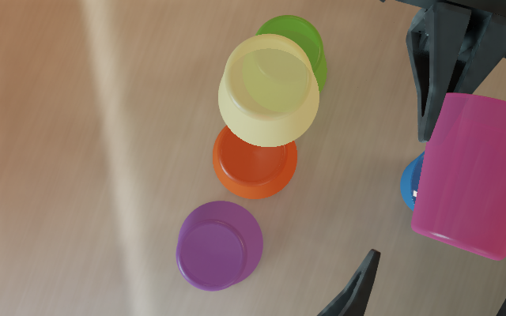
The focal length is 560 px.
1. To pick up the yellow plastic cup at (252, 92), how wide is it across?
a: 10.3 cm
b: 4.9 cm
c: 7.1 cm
c
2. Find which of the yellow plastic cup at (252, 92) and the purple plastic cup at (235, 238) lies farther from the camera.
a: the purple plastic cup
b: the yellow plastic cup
a
